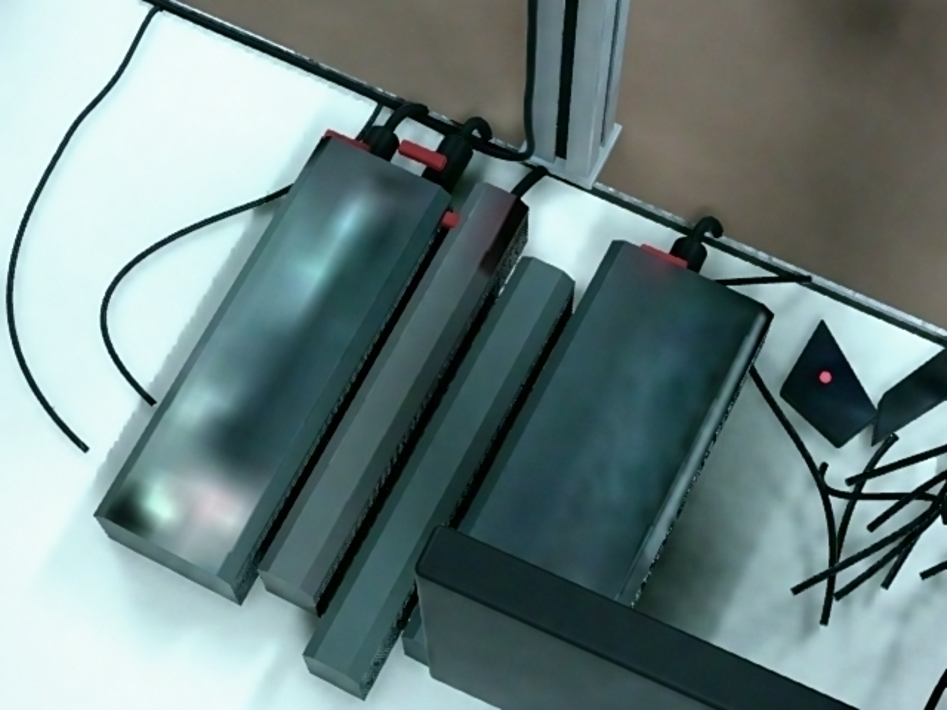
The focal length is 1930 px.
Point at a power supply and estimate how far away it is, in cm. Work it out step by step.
Pixel: (446, 450)
Edge pixels: (330, 683), (553, 266)
Span in the image = sqrt((553 - 330)^2 + (683 - 266)^2) = 473 px
True span ≈ 27.6 cm
Distance from the camera = focal length * true span / span in the image = 1930 * 27.6 / 473 = 112.6 cm
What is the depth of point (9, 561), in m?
1.14
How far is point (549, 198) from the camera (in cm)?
121.8
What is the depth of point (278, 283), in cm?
113.6
